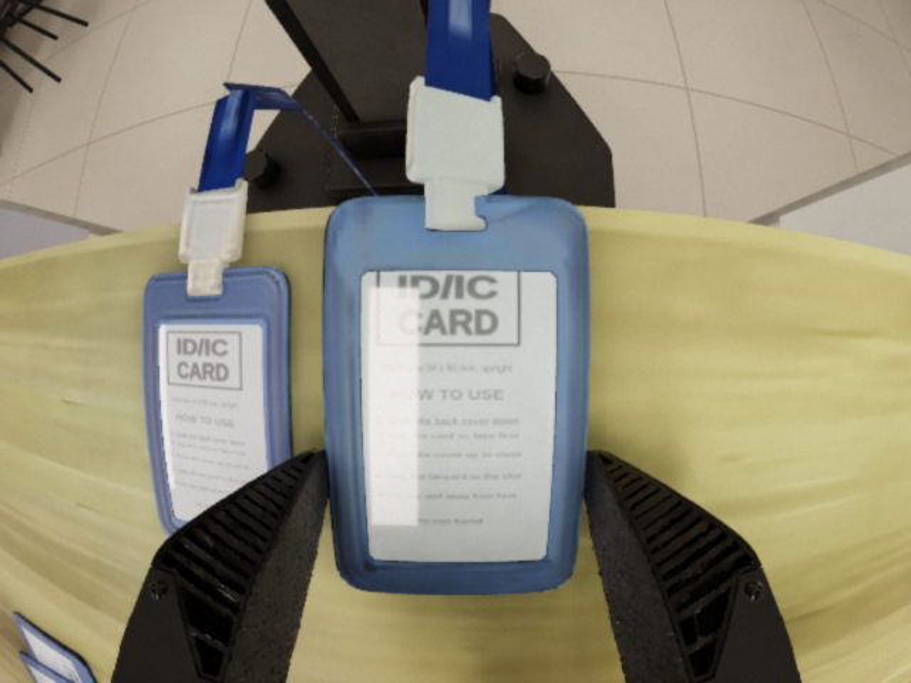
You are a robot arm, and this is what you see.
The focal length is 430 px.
(1) I need the approach-axis distance from the fingertips to the white clip at [454, 135]. Tell me briefly.
Solution: Estimated 2.8 centimeters.
(2) In 3D, how far are the fingertips from the blue lanyard at [456, 59]? Tell me briefly.
Solution: 10.9 centimeters in a straight line.
